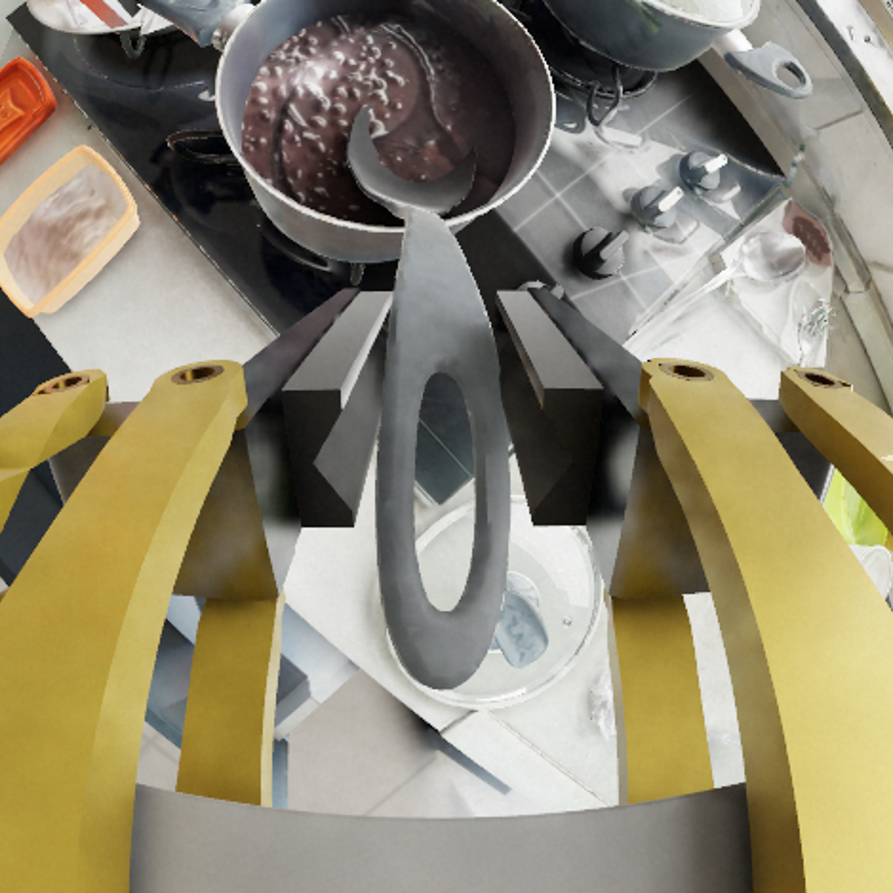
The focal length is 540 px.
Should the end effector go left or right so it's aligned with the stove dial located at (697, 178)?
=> right
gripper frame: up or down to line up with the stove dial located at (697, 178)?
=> up
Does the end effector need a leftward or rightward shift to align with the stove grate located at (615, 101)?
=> right
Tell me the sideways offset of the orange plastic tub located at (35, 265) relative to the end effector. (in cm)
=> left: 28.0 centimeters
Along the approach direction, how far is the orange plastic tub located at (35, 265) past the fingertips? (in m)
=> approx. 0.184 meters
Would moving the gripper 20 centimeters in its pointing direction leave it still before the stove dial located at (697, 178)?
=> yes
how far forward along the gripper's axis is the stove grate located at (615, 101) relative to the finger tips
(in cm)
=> approx. 28.0 centimeters
